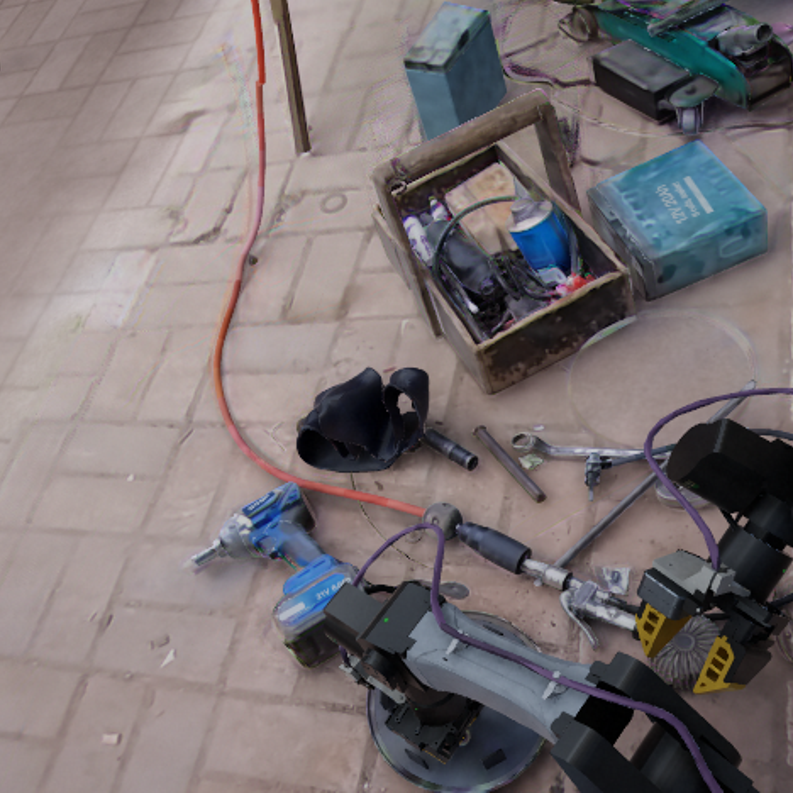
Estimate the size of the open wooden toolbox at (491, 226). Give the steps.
True size ≈ 33.2 cm
Opposite edges: (446, 132), (557, 361)
Size in pixels = sqrt((557 - 446)^2 + (361 - 132)^2) = 254 px
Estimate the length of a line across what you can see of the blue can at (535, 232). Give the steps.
True size ≈ 10.3 cm
Opposite edges: (520, 198), (552, 267)
Size in pixels = sqrt((552 - 520)^2 + (267 - 198)^2) = 76 px
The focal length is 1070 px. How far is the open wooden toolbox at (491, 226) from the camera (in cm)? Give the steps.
Depth = focal length * true size / size in pixels = 1070 * 33.2 / 254 = 139.9 cm
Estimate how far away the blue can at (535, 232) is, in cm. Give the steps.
Depth = focal length * true size / size in pixels = 1070 * 10.3 / 76 = 145.0 cm
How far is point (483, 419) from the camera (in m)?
1.398
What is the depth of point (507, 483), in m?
1.320
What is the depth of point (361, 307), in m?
1.621
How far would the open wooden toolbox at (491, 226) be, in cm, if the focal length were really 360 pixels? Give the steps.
Depth = focal length * true size / size in pixels = 360 * 33.2 / 254 = 47.1 cm
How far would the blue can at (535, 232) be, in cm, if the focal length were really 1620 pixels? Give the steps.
Depth = focal length * true size / size in pixels = 1620 * 10.3 / 76 = 219.6 cm
